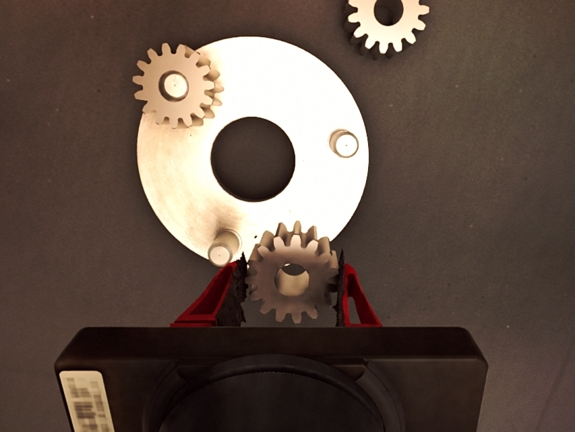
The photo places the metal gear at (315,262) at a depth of 17.8 cm.
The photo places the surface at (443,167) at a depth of 24.9 cm.
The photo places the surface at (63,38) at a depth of 24.2 cm.
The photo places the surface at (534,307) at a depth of 26.7 cm.
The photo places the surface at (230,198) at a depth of 25.1 cm.
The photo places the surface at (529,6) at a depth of 22.7 cm.
